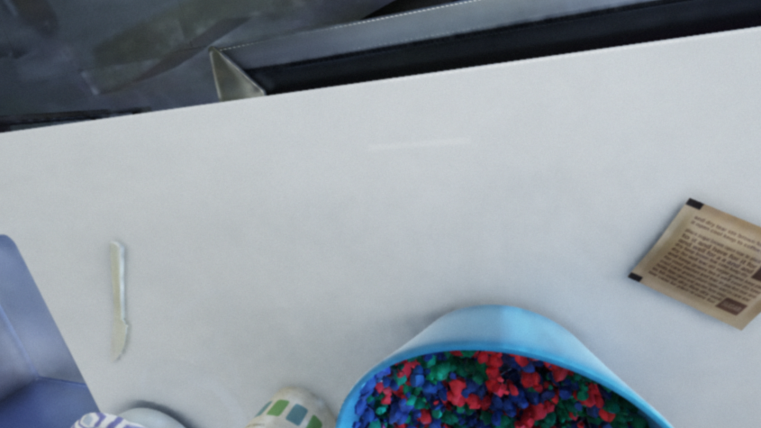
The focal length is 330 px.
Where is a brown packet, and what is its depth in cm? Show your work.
Location: (717, 260)
Opposite edges: (707, 314), (750, 222)
Span in pixels = sqrt((750 - 707)^2 + (314 - 222)^2) = 102 px
Physical span: about 5.3 cm
Depth = focal length * physical span / span in pixels = 330 * 5.3 / 102 = 17.1 cm
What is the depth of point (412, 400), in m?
0.19
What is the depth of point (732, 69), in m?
0.14
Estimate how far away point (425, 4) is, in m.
0.82
